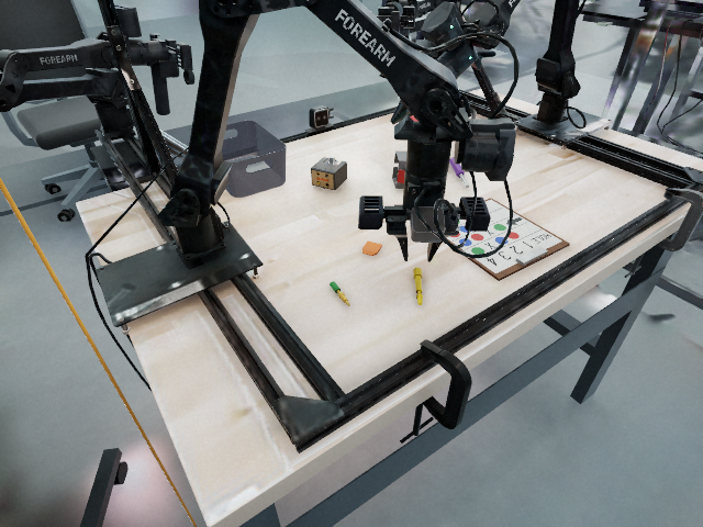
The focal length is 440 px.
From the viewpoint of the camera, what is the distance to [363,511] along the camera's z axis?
120.9 centimetres

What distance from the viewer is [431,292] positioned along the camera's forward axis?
673 millimetres

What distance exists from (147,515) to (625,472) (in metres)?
1.360

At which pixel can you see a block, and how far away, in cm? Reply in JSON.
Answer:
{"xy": [338, 178], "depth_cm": 91.2}

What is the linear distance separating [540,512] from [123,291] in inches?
47.24

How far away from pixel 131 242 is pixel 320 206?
1.144 feet

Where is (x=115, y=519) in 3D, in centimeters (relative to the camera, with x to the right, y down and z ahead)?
(-63.9, 69.6, 119.7)

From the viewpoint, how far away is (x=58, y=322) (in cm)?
177.3

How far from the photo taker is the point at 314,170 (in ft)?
2.964

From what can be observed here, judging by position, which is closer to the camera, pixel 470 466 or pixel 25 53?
pixel 25 53

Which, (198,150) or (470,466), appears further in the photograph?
(470,466)

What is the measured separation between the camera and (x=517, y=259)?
0.716 metres

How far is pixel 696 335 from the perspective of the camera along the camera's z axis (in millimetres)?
1691

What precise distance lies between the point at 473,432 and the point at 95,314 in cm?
152.8

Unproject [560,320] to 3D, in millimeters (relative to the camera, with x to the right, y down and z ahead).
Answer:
(679, 184, 1431)

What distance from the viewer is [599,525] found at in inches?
46.33

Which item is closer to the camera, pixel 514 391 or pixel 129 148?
pixel 514 391

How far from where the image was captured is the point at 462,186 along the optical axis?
929 millimetres
